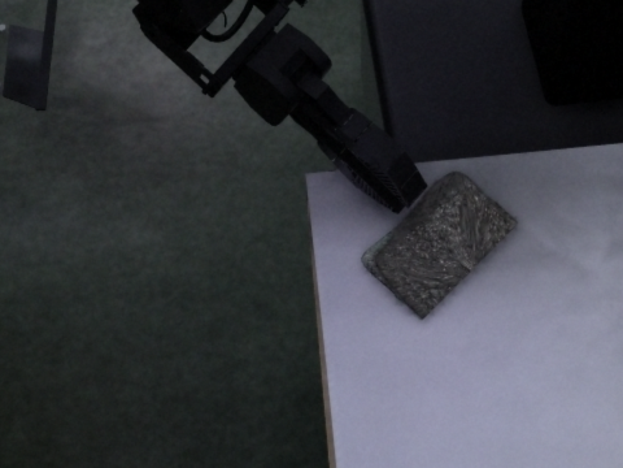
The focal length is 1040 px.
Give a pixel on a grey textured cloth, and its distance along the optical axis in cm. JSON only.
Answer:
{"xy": [438, 255], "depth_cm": 92.1}

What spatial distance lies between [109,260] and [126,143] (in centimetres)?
22.1

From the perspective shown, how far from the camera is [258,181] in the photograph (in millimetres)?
1709

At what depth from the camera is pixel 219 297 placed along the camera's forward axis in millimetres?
1613

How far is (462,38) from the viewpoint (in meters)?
1.423

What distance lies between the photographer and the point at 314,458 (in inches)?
58.50

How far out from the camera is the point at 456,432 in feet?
2.812

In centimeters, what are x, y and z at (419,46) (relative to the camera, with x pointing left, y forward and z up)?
(-14.8, 142.0, 25.6)

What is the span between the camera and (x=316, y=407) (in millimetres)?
1522

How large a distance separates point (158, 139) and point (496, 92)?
632 mm

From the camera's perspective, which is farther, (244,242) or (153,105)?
(153,105)

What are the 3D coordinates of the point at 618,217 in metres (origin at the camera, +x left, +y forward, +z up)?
(-0.279, 0.944, 0.015)

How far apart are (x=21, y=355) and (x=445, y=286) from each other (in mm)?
885

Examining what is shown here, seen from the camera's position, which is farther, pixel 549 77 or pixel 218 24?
pixel 218 24

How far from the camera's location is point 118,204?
1.701 m

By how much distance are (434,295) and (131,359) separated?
77.7 centimetres

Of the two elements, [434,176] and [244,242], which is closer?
[434,176]

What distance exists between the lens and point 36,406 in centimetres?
154.3
